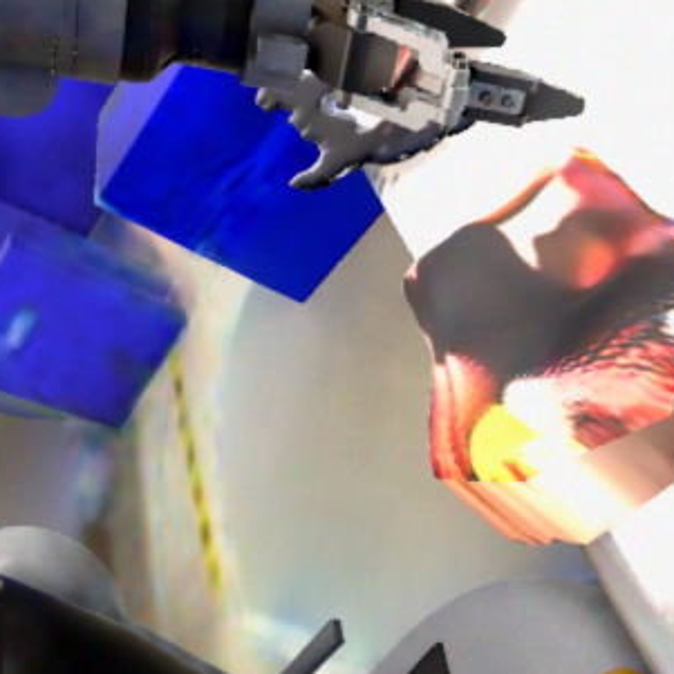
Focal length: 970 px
How far does the camera sit from the printed bag located at [534, 354]? approx. 54.3cm
does the spot at pixel [139, 61] sit closer to the lens than the spot at pixel [5, 616] does yes
Along the viewing direction, how far away is the spot at pixel [350, 14]? approx. 40.2cm
Compute the depth of the spot at pixel [469, 95] in camera coordinates. approx. 40.7cm
In this picture, how far from the camera is the spot at pixel [513, 634]? approx. 88.7cm
